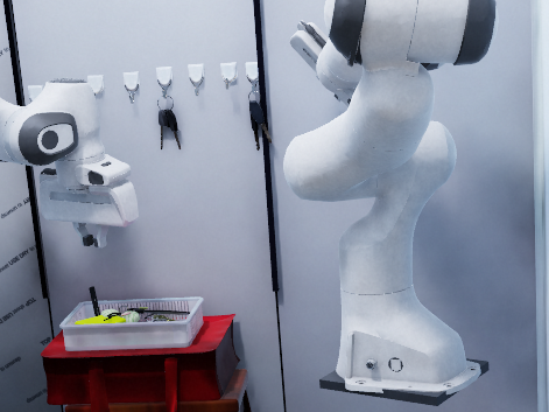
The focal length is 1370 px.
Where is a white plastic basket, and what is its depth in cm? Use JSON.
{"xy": [140, 329], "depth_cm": 239.8}
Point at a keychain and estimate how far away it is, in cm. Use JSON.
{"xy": [110, 313], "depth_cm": 249.0}
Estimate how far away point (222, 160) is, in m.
2.476
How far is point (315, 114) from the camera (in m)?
2.420
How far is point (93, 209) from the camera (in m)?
2.372
